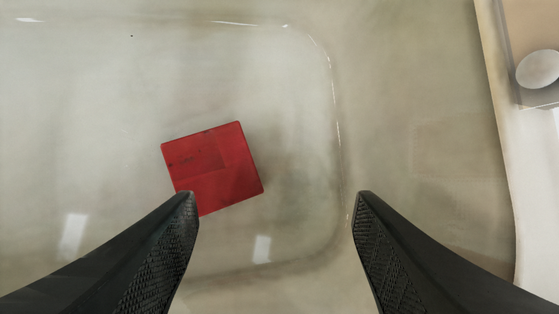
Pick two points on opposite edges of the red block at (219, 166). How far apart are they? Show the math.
Real size ≈ 5.0 cm
Endpoints: (172, 183), (251, 155)
Size in the image = √((251 - 172)² + (183 - 155)²) = 84 px
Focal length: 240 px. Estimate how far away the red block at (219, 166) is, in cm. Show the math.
Depth = focal length × real size / size in the image = 240 × 5.0 / 84 = 14.3 cm
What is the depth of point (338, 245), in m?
0.198
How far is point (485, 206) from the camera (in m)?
0.100
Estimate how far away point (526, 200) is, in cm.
8.0
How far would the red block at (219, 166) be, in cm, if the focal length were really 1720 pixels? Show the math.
Depth = focal length × real size / size in the image = 1720 × 5.0 / 84 = 102.4 cm
